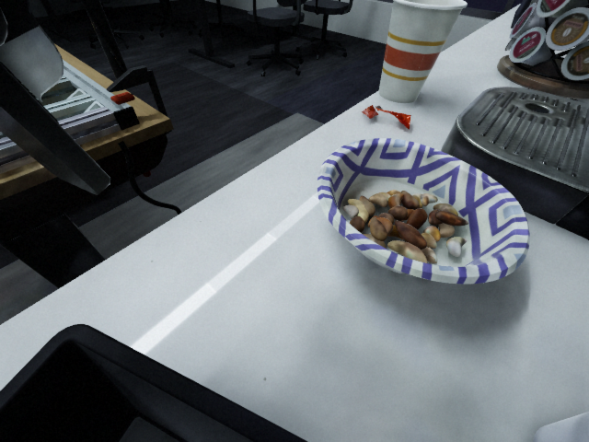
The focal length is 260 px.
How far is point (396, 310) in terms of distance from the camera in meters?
0.17

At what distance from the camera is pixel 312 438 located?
0.417ft

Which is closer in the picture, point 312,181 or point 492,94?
point 312,181

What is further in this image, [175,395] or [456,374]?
[456,374]

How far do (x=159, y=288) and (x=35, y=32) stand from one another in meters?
0.15

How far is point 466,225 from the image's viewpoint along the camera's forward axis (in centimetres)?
21.7

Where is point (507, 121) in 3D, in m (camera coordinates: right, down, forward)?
(0.221, -0.104, 0.271)

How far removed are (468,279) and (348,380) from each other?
0.287 feet

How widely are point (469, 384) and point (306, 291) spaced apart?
10.4 centimetres

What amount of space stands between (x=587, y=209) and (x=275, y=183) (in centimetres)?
25.6

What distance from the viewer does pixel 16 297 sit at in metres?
1.04

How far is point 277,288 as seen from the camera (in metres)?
0.18

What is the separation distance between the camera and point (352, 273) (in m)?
0.19

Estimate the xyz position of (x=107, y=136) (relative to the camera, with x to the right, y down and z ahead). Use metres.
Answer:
(-0.359, -0.162, 0.502)

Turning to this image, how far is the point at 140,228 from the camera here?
1.30 metres

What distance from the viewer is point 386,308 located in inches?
6.79

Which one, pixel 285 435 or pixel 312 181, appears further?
pixel 312 181
